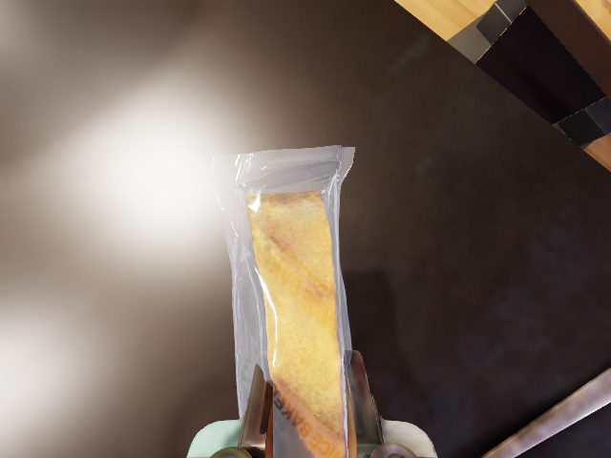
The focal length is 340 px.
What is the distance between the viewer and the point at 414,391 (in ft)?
0.69

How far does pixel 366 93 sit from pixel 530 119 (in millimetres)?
111

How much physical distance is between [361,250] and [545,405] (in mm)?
148

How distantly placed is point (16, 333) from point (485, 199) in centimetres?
30.2

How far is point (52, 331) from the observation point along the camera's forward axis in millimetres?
205

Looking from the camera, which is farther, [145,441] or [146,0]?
[146,0]

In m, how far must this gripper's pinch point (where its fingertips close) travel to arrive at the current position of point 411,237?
0.13

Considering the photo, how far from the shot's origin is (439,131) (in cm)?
22.4

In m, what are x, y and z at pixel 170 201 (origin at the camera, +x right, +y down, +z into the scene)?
(-0.085, -0.017, 0.214)

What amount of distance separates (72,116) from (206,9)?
11.3 centimetres

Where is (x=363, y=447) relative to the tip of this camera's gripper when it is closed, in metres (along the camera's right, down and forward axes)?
(0.012, 0.003, -0.038)

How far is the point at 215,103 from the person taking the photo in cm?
22.1

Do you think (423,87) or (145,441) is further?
(423,87)

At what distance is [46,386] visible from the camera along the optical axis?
0.20 metres

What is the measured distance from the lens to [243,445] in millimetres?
81

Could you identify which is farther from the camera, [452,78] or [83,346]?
[452,78]

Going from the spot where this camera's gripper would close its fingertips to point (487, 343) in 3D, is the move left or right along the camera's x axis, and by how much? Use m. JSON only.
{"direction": "right", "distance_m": 0.112}

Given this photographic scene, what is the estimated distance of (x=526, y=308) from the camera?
21.5 centimetres

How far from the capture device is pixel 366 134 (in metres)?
0.22

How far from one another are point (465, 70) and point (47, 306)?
30.7cm

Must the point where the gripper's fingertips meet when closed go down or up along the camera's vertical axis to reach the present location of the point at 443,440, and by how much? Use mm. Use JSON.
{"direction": "down", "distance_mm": 80}

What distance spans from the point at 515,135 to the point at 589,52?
169mm

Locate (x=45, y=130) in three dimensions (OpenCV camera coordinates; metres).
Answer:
(-0.165, -0.063, 0.216)

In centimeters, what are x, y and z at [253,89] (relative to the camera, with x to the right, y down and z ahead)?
(-3.4, -9.2, 22.3)

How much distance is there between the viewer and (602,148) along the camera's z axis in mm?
1024
